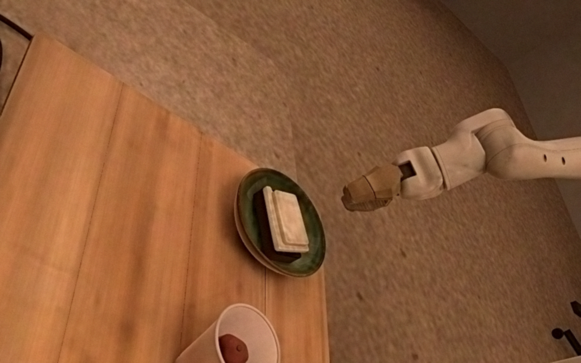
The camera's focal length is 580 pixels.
**Okay, the off-white stepped block located at (284, 206) versus the spot at pixel (47, 228): which one's closer to the camera?**
The spot at pixel (47, 228).

**What's the spatial distance between the off-white stepped block located at (284, 206) and the spot at pixel (352, 171)?**
139.3 cm.

**camera to the spot at pixel (302, 285) longer than camera to the spot at pixel (210, 263)?**
Yes.

**Estimate the distance from the camera to the spot at pixel (424, 299).**
226.9 cm.

**Checking: how far is the spot at pixel (0, 184) from my camera right now?**
69.6 cm.

**The spot at pixel (68, 29) — depth?**
155.5 cm.

**Looking at this photo, what's the depth of the spot at pixel (352, 171)?**
233.9 cm.

**Between the spot at pixel (302, 285) and the spot at pixel (424, 299), what's the distance?**
137.2 cm.

